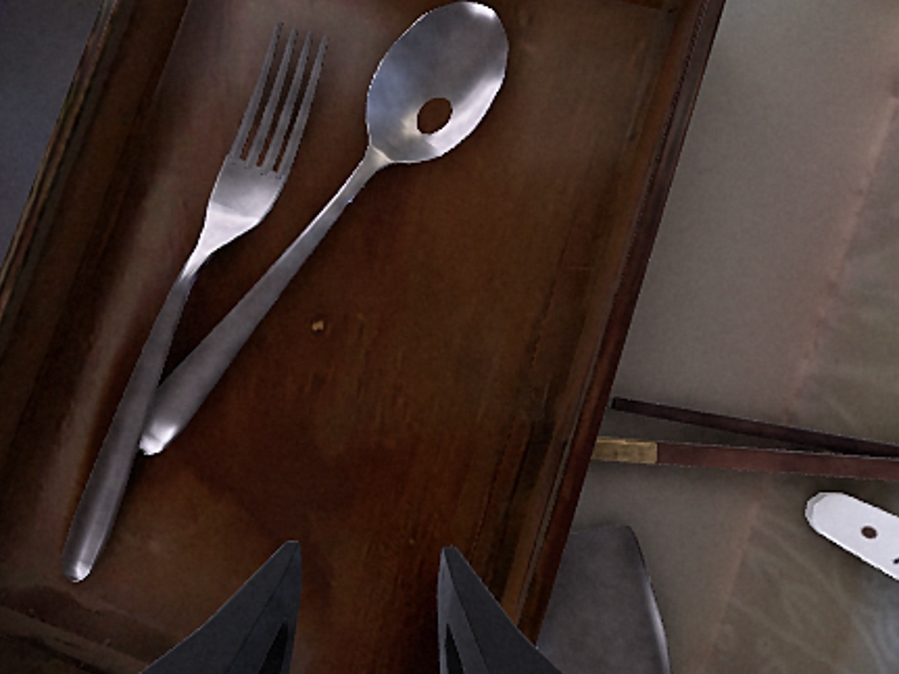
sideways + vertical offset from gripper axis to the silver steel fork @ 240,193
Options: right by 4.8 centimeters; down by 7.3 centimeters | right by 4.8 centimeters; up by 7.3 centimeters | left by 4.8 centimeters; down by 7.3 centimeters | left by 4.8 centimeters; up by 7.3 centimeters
left by 4.8 centimeters; up by 7.3 centimeters

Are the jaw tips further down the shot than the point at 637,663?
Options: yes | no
no

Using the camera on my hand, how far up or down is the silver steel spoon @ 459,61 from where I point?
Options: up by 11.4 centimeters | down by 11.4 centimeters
up by 11.4 centimeters

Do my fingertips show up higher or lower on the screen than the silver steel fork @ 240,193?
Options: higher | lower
lower

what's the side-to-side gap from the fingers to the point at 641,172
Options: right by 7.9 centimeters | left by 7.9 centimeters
right by 7.9 centimeters

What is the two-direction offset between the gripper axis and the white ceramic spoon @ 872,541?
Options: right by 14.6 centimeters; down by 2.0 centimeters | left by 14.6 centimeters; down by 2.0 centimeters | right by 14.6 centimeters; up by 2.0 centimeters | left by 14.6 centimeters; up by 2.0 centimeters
right by 14.6 centimeters; down by 2.0 centimeters

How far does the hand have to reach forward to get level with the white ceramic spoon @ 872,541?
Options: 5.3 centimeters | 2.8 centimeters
2.8 centimeters

